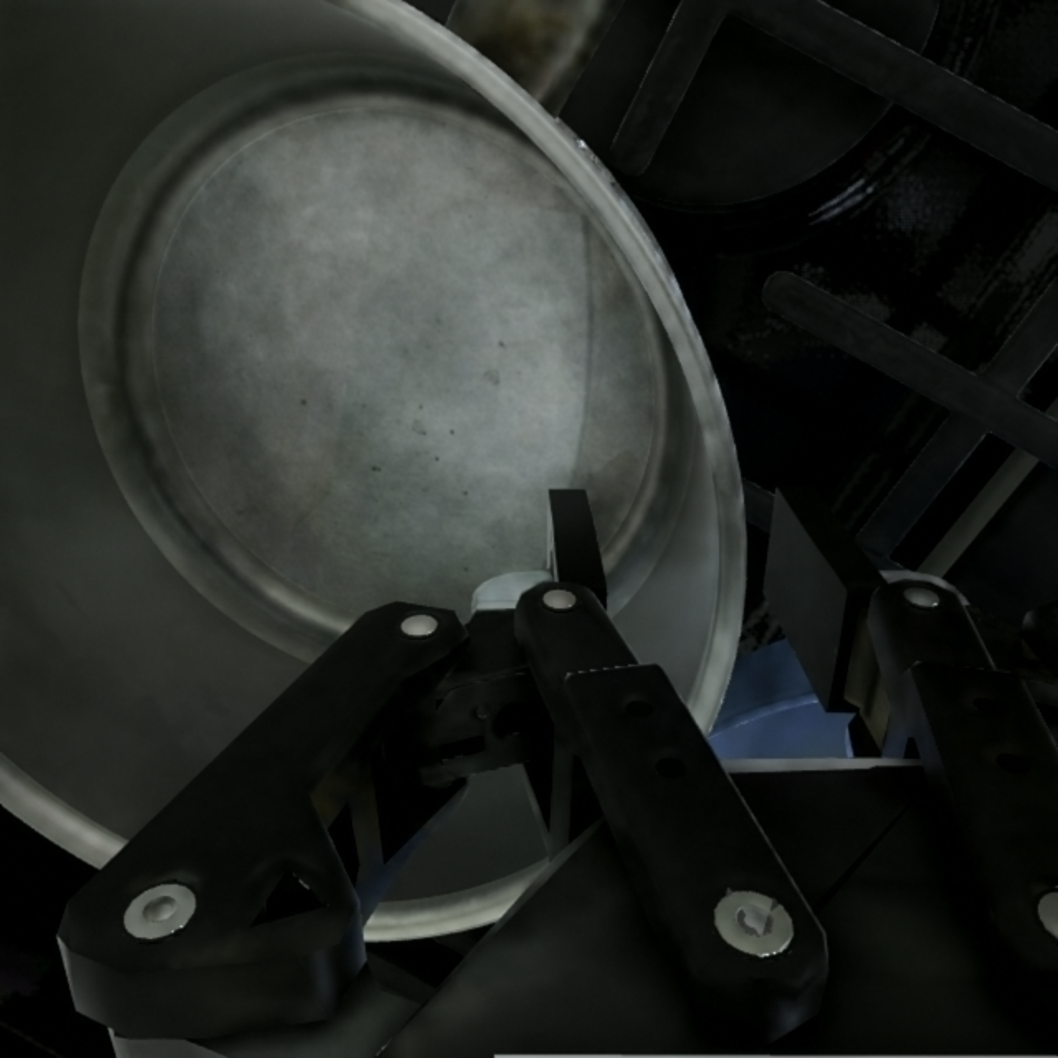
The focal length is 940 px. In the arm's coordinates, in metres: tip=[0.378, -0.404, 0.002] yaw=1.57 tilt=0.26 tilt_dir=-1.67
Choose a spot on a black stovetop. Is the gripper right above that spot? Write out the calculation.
Black stovetop: pixel (1038, 149)
Where the gripper would land: (696, 444)
Gap right in the picture ≈ 0.065 m
Gap up in the picture ≈ 0.064 m
Picture right, in the arm's axes = (cos(yaw), sin(yaw)) = (cos(1.57), sin(1.57)) = (0.001, 1.000)
Picture up, in the arm's axes = (-sin(yaw), cos(yaw)) = (-1.000, 0.001)
Move = gap right × picture right + gap up × picture up = 0.065 × (0.001, 1.000) + 0.064 × (-1.000, 0.001) = (-0.064, 0.065) m
Target = tip + move = (0.378, -0.404) + (-0.064, 0.065) = (0.314, -0.339) m
Length of the move = √((-0.064)² + 0.065²) = 0.091 m
Lined up (within 0.02 m)? 0.091 ≥ 0.02, so no
